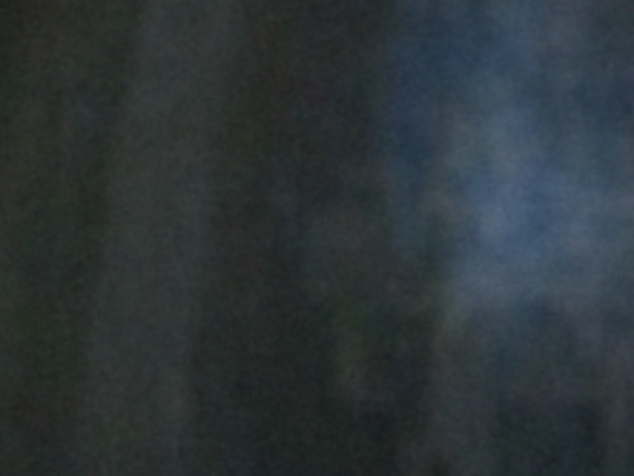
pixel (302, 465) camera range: 0.661 m
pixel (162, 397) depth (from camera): 0.667 m
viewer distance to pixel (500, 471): 0.653 m
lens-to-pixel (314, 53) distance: 0.652 m
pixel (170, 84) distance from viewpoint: 0.661 m
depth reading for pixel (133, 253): 0.667 m
